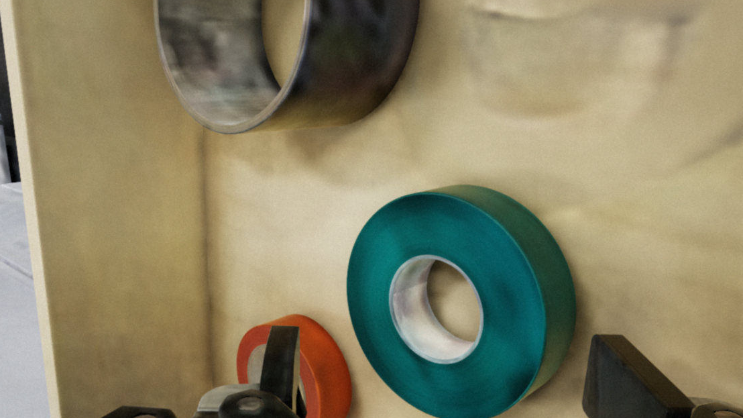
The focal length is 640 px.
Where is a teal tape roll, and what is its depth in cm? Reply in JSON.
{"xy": [513, 290], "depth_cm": 17.8}
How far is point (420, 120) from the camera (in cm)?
21.2
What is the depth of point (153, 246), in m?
0.295
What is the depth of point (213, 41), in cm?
24.1
